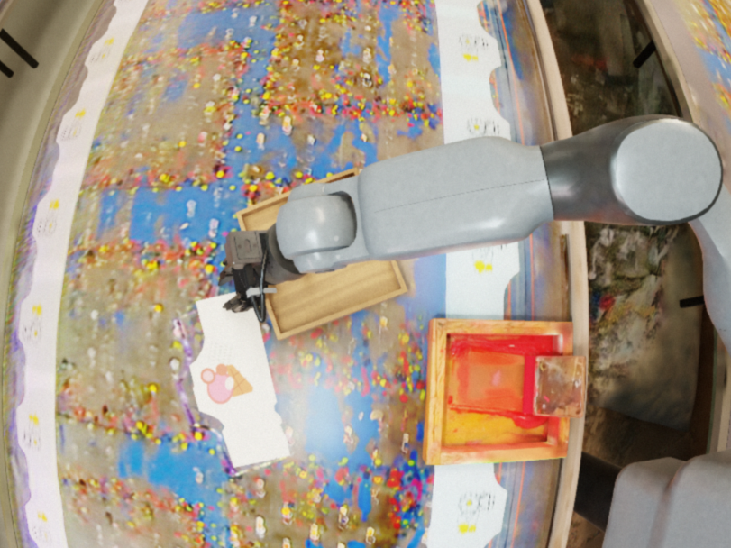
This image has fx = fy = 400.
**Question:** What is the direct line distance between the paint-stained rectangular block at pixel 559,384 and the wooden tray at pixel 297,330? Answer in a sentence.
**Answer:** My estimate is 450 mm.

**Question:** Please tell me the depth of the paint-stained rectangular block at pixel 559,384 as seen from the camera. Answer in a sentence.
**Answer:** I'd estimate 602 mm.

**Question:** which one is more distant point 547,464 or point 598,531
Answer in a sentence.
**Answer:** Point 598,531 is further.

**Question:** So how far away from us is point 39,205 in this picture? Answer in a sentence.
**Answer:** It's roughly 714 mm from the lens.

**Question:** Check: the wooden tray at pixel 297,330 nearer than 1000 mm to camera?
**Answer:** yep

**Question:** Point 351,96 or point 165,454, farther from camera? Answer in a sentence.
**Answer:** Point 351,96 is deeper.

